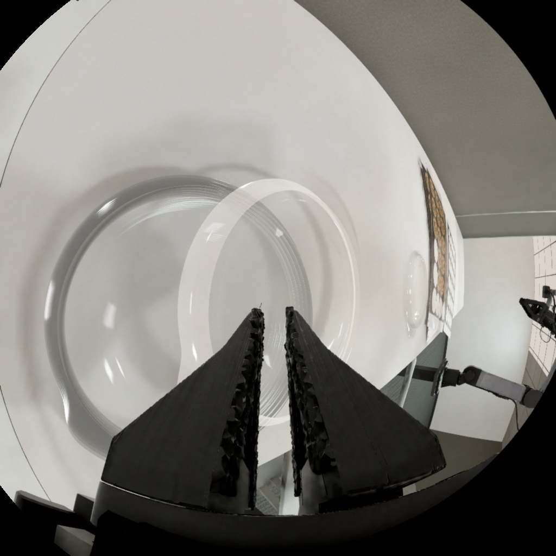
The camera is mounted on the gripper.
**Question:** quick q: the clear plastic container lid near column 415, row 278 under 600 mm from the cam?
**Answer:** Yep.

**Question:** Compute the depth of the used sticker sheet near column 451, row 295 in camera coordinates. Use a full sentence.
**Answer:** From where the picture was taken, the used sticker sheet near column 451, row 295 is about 835 mm away.

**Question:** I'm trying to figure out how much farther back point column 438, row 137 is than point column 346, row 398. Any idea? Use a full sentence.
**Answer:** The distance from the camera to point column 438, row 137 exceeds that to point column 346, row 398 by 449 mm.

